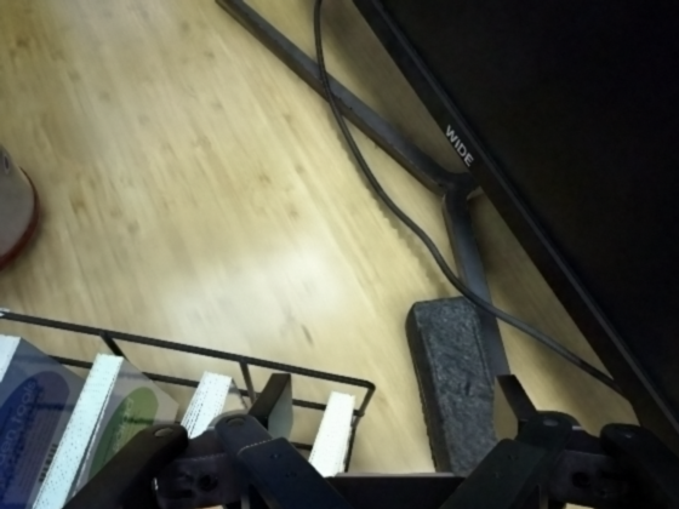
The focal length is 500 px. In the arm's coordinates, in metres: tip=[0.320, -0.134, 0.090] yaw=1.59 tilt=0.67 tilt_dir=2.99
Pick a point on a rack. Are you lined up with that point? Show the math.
Rack: at (367, 384)
Spot straight below the gripper: (357, 448)
Error right in the image ≈ -0.005 m
Error up in the image ≈ 0.015 m
Image right, in the arm's axes = (cos(yaw), sin(yaw)) = (cos(1.59), sin(1.59)) = (-0.019, 1.000)
Image up, in the arm's axes = (-sin(yaw), cos(yaw)) = (-1.000, -0.019)
Move = error right * image right + error up * image up = -0.005 * (-0.019, 1.000) + 0.015 * (-1.000, -0.019) = (-0.015, -0.005) m
Goal = tip + move = (0.320, -0.134) + (-0.015, -0.005) = (0.305, -0.139) m
Length of the move = sqrt((-0.015)^2 + (-0.005)^2) = 0.016 m
Lined up (within 0.02 m)? 0.016 < 0.02, so yes
